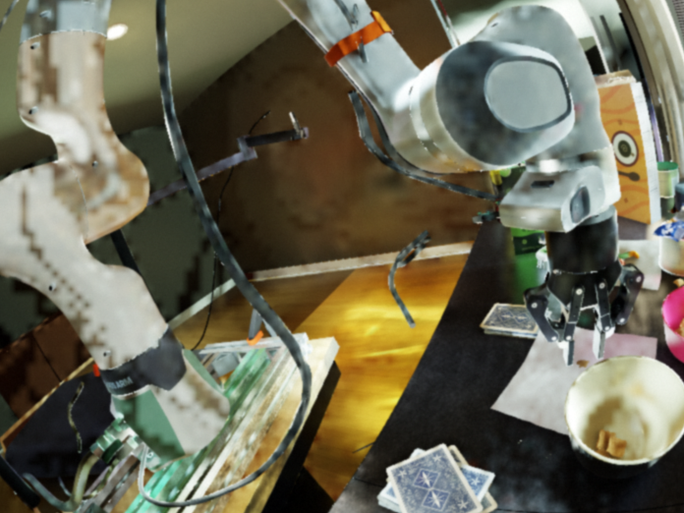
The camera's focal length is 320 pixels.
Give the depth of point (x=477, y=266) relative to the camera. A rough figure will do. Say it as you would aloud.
Twenty-four inches.
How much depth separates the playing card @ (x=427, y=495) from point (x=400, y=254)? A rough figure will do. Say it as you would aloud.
Six inches.
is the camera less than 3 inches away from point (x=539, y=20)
No.
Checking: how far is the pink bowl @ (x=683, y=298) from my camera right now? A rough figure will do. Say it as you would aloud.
Nine inches.
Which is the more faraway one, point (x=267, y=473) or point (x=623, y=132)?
Point (x=623, y=132).
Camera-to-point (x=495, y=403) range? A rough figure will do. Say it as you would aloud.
Twelve inches.
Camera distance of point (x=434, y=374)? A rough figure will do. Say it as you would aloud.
Fifteen inches.
